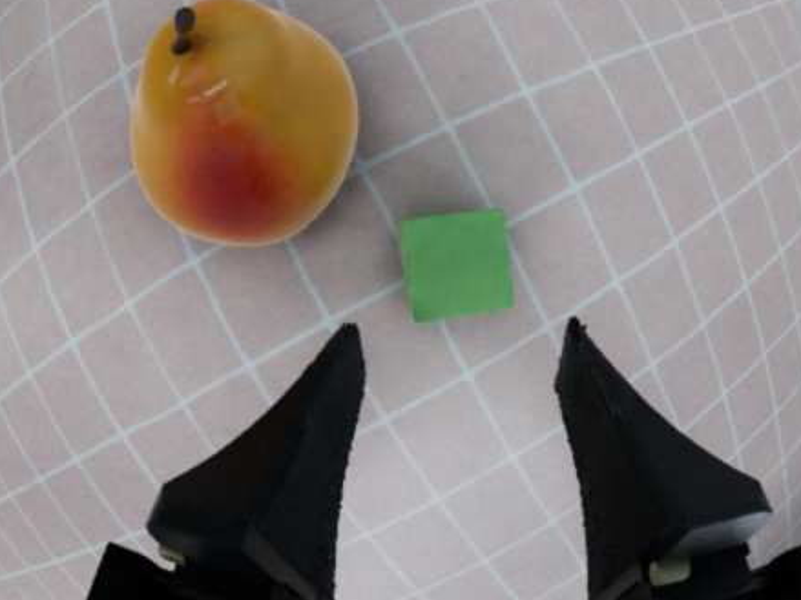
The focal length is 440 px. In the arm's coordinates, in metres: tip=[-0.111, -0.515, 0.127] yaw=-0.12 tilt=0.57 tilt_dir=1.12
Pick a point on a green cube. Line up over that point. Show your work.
Green cube: at (473, 254)
Where the gripper would land: (435, 320)
Error right in the image ≈ 0.007 m
Error up in the image ≈ 0.027 m
Image right, in the arm's axes = (cos(yaw), sin(yaw)) = (cos(-0.12), sin(-0.12)) = (0.993, -0.120)
Image up, in the arm's axes = (-sin(yaw), cos(yaw)) = (0.120, 0.993)
Move = error right · image right + error up · image up = 0.007 · (0.993, -0.120) + 0.027 · (0.120, 0.993) = (0.010, 0.026) m
New position = tip + move = (-0.111, -0.515) + (0.010, 0.026) = (-0.101, -0.489) m
Distance to move = √(0.010² + 0.026²) = 0.028 m
Lined up before moving (within 0.02 m)? 0.028 ≥ 0.02, so no
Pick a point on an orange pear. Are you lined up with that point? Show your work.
Orange pear: at (256, 82)
Where the gripper would land: (435, 320)
Error right in the image ≈ -0.053 m
Error up in the image ≈ 0.067 m
Image right, in the arm's axes = (cos(yaw), sin(yaw)) = (cos(-0.12), sin(-0.12)) = (0.993, -0.120)
Image up, in the arm's axes = (-sin(yaw), cos(yaw)) = (0.120, 0.993)
Move = error right · image right + error up · image up = -0.053 · (0.993, -0.120) + 0.067 · (0.120, 0.993) = (-0.045, 0.073) m
New position = tip + move = (-0.111, -0.515) + (-0.045, 0.073) = (-0.156, -0.442) m
Distance to move = √((-0.045)² + 0.073²) = 0.086 m
Lined up (within 0.02 m)? 0.086 ≥ 0.02, so no
